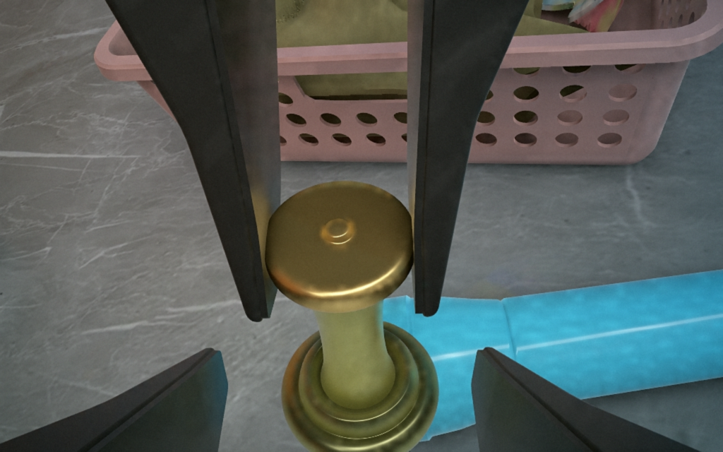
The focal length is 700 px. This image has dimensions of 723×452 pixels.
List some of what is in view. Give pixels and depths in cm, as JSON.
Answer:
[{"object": "small brass knob", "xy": [320, 268], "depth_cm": 9.3}]

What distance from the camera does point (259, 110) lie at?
100mm

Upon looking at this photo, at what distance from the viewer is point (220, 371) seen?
0.124 metres

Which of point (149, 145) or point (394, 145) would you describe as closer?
point (394, 145)

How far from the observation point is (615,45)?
0.234 meters

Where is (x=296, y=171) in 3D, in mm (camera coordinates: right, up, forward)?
(-33, 27, 353)

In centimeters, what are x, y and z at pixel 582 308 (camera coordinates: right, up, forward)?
(6.9, -2.6, 22.0)

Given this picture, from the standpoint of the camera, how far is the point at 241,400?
276mm

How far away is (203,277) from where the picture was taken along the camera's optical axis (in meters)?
0.323

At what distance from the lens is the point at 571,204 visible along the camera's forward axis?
29.8cm

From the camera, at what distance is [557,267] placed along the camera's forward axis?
279 millimetres

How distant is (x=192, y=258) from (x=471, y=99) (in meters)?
0.267

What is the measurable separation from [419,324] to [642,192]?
0.130 metres

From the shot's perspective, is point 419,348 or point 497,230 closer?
point 419,348

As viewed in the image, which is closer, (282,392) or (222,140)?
(222,140)

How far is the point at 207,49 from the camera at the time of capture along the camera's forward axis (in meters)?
0.081

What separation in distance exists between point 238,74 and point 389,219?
0.028 meters
